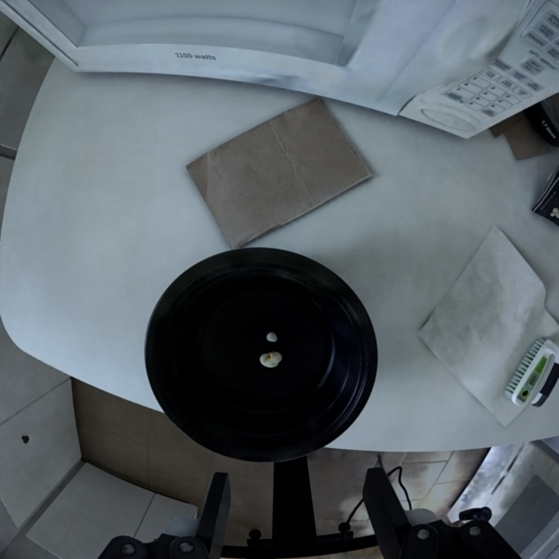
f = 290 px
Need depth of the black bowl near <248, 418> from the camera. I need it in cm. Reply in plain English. I'd say 24.5 cm.
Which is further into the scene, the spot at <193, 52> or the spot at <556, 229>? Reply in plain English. The spot at <556, 229>, it's more distant.
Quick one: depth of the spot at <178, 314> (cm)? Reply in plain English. I'd estimate 20.9 cm.
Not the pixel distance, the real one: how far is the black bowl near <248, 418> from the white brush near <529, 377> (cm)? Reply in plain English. It comes to 38.6 cm.
